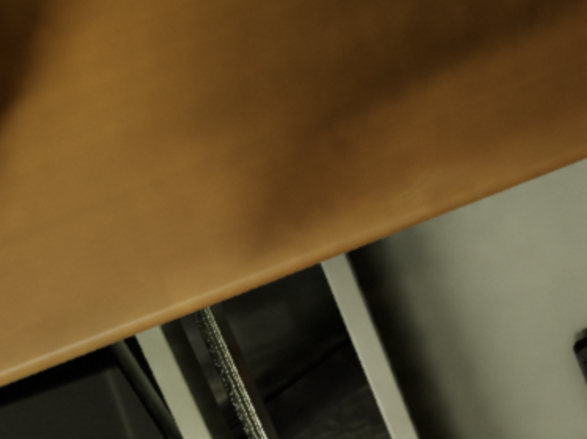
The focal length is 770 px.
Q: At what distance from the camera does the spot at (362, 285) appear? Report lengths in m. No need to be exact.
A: Approx. 0.36 metres.
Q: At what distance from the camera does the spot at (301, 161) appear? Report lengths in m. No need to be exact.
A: Approx. 0.18 metres.
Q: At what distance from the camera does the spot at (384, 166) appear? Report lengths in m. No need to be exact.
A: Approx. 0.19 metres.
